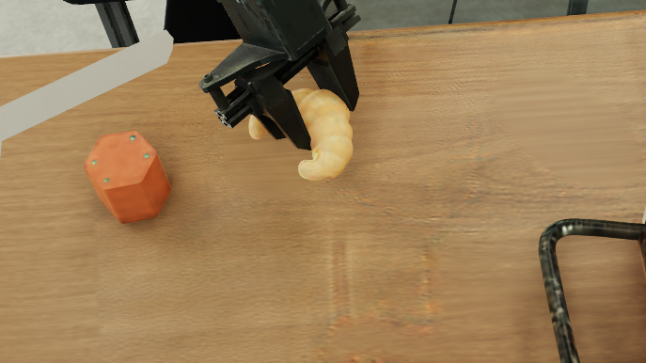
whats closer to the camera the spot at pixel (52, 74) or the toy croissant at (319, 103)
toy croissant at (319, 103)
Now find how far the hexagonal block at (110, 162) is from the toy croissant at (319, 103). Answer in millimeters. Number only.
130
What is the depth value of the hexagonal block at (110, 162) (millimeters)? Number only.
585
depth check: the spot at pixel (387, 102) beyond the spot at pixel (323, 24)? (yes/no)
yes
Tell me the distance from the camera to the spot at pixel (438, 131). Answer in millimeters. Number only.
625
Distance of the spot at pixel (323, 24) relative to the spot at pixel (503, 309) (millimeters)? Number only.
187
